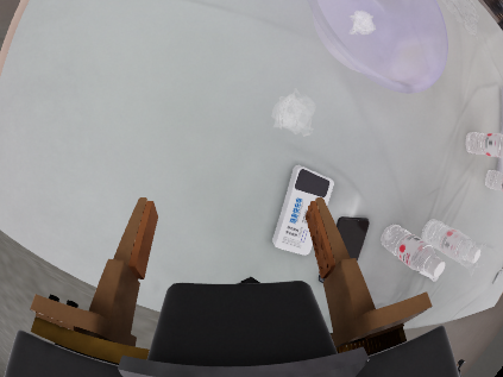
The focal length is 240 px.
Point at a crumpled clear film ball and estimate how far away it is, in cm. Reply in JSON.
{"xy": [293, 117], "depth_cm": 35.7}
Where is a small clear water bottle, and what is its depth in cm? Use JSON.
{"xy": [390, 239], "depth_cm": 39.8}
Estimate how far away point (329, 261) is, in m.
0.079
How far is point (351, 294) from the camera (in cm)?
6.3
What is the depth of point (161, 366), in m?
0.017
